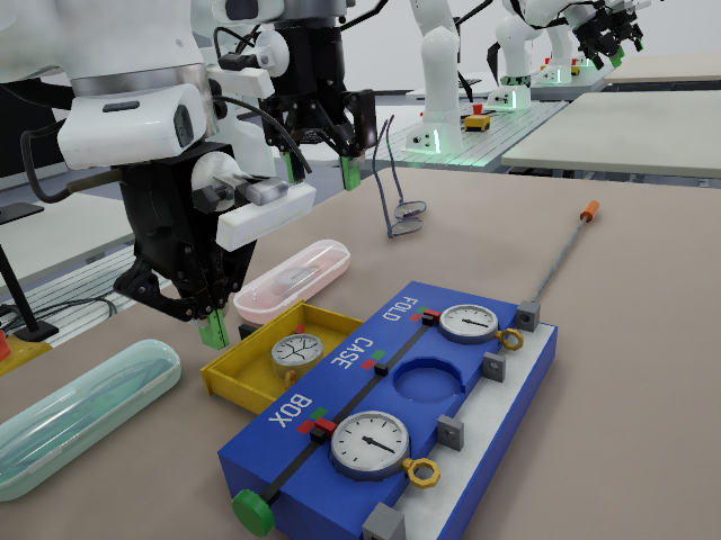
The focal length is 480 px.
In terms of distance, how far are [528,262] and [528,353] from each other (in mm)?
228

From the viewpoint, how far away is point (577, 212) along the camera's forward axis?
27.59 inches

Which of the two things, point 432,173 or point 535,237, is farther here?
point 432,173

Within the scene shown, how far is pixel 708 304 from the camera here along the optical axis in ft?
1.52

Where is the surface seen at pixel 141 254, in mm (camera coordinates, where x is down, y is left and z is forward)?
(-11, 164, 358)

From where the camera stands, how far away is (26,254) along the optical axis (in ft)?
3.86

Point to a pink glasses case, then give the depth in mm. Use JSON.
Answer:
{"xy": [256, 294], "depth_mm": 492}

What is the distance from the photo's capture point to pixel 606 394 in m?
0.37

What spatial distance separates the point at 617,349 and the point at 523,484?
176mm

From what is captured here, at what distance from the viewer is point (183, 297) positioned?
0.41 m

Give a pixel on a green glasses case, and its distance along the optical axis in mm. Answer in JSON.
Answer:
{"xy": [68, 423], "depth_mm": 351}

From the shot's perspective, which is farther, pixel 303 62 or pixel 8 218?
pixel 8 218

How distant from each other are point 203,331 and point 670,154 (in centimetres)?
130.5

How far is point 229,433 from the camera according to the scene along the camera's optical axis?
14.49 inches

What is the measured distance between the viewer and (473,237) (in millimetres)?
653

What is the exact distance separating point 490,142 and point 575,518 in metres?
1.58

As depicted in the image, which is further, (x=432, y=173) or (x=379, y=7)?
(x=379, y=7)

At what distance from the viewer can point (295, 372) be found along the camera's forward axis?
39.6cm

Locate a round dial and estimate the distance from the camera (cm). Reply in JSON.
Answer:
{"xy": [471, 333], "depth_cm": 36.6}

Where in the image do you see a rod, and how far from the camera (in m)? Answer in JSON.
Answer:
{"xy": [592, 207], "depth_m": 0.666}

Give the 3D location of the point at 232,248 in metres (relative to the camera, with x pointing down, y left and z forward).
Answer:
(-0.013, 0.077, 0.289)
